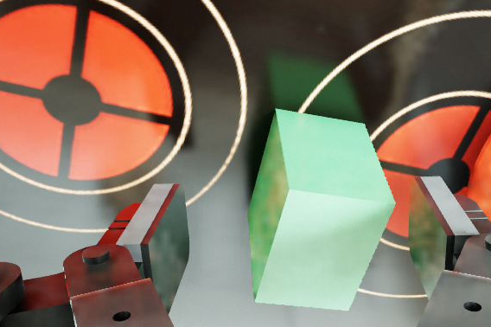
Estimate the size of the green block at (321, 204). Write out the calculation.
Real size ≈ 5.2 cm
Opposite edges: (304, 307), (336, 119)
Size in the image = √((336 − 304)² + (307 − 119)²) = 191 px
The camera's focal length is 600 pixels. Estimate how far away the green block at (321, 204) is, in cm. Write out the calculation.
Depth = focal length × real size / size in the image = 600 × 5.2 / 191 = 16.3 cm
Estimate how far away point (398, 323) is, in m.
0.227
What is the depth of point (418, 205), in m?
0.145
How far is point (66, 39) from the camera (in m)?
0.148
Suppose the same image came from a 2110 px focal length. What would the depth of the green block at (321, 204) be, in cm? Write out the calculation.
Depth = focal length × real size / size in the image = 2110 × 5.2 / 191 = 57.4 cm
